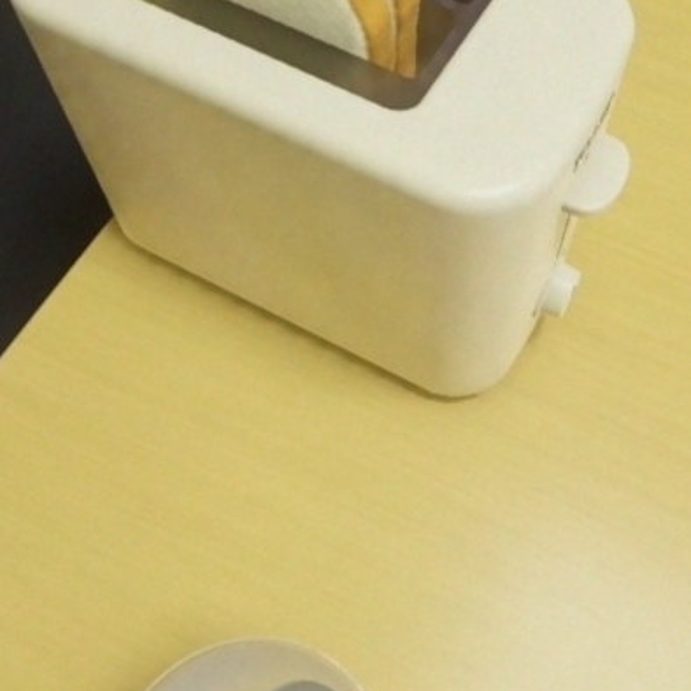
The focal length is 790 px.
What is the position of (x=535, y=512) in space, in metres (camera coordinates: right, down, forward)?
(0.092, 0.080, 0.373)

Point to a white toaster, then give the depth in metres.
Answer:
[337, 202], 0.285 metres

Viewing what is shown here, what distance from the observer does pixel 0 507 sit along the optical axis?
38.8 cm

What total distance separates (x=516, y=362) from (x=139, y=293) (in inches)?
7.95

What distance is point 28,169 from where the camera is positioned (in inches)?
20.56

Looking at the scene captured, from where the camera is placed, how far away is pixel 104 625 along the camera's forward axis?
0.363 m

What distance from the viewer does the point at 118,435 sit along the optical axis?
15.77 inches

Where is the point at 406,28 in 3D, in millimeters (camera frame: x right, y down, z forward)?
(23, -117, 290)

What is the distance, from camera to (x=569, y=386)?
15.73 inches

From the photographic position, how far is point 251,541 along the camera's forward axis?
14.76 inches

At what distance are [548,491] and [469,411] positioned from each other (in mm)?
55

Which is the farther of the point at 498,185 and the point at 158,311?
the point at 158,311

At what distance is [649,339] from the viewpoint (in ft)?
1.341

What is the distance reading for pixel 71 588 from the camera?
371 millimetres

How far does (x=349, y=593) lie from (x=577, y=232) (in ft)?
0.762
